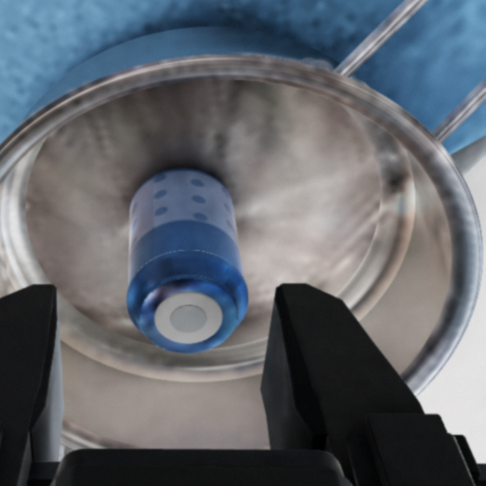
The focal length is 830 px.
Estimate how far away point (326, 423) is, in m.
0.115
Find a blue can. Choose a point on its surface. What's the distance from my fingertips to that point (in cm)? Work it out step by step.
Where the fingertips would meet: pixel (163, 320), depth ≈ 15.1 cm
Blue can: pixel (186, 214), depth ≈ 15.5 cm
Ahead = object depth - fingertip depth = 15.5 - 15.1 = 0.4 cm
Right of the fingertips ≈ 0.4 cm
Down from the fingertips ≈ -1.9 cm
Total distance = √(ahead² + right² + down²) = √(0.4² + 0.4² + (-1.9)²) = 2.0 cm
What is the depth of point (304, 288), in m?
0.142
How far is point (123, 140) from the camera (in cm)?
16.7
